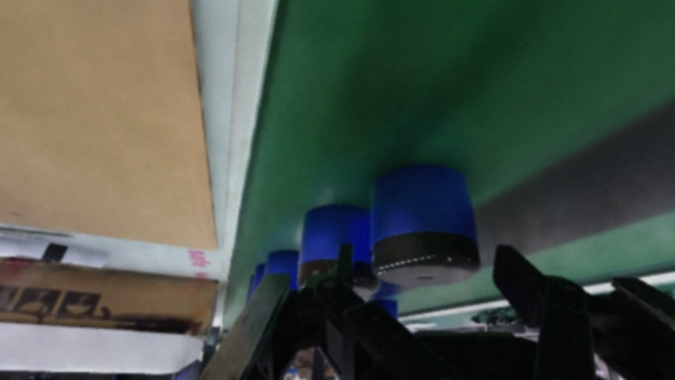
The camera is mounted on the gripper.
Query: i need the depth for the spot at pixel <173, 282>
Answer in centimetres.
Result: ~38.5 centimeters
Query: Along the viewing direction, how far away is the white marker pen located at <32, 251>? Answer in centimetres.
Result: ~27.3 centimeters
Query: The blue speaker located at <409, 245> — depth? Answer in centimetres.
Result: ~14.2 centimeters
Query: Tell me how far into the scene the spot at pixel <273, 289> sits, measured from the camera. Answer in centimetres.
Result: ~10.4 centimeters
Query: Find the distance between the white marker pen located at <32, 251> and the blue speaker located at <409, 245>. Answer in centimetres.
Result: ~31.8 centimeters
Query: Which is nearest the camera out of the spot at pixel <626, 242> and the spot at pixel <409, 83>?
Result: the spot at pixel <409, 83>
